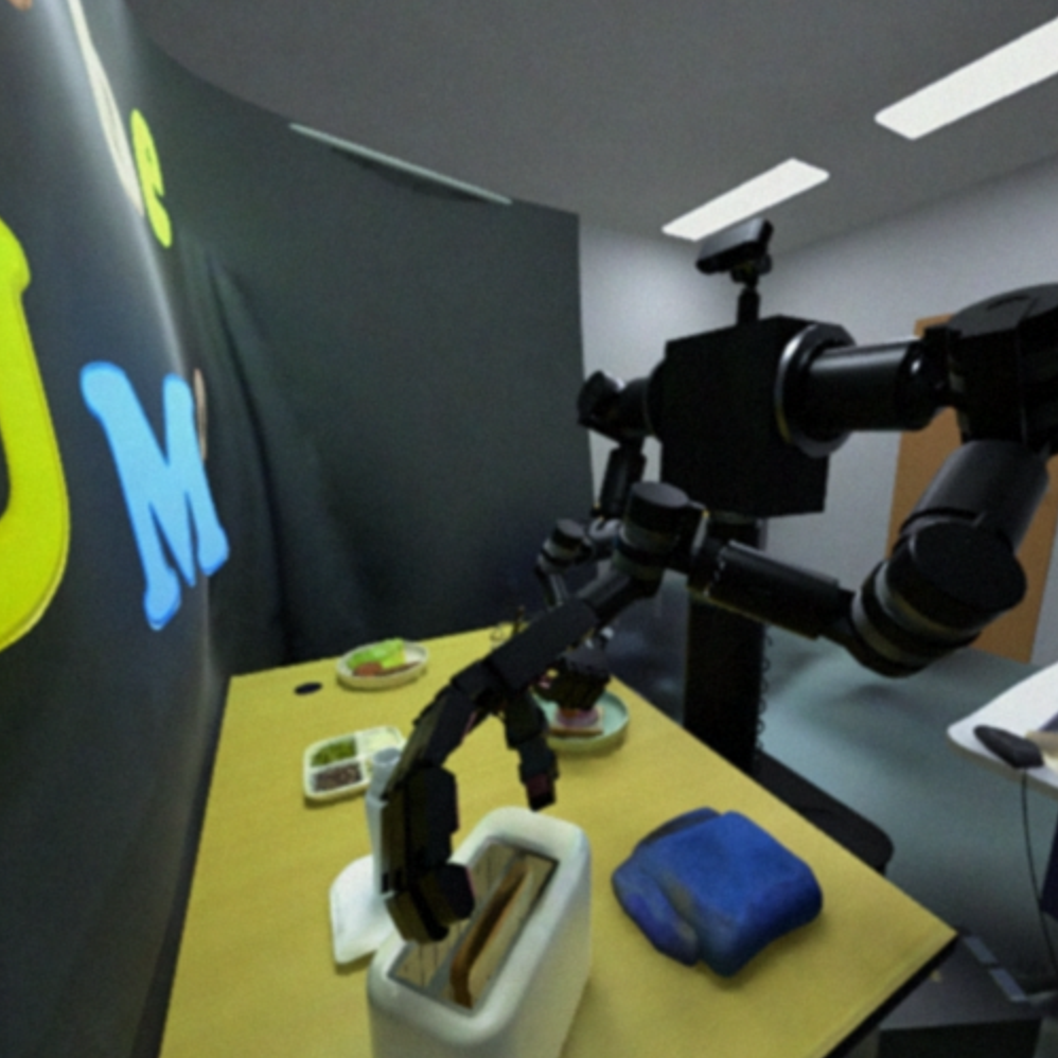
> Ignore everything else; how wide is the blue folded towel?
Maybe 21.0 centimeters.
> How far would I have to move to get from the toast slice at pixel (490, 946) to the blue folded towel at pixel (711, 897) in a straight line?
roughly 28.8 centimeters
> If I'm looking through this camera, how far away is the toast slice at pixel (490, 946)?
Maybe 41.5 centimeters.
